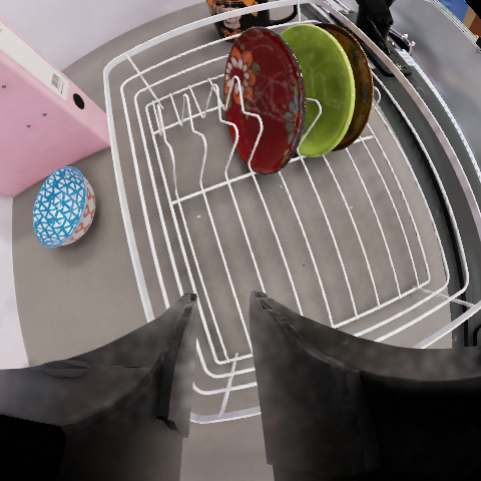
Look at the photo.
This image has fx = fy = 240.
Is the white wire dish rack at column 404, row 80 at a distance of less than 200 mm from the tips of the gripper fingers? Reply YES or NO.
NO
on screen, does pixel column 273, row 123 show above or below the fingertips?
above
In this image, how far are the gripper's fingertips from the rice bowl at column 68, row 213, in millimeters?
334
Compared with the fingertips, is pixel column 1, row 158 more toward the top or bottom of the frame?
top
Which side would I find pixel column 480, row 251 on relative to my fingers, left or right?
right
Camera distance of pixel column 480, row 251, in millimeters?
189
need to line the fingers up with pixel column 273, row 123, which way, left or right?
right
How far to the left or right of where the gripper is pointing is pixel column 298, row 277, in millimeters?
right 97
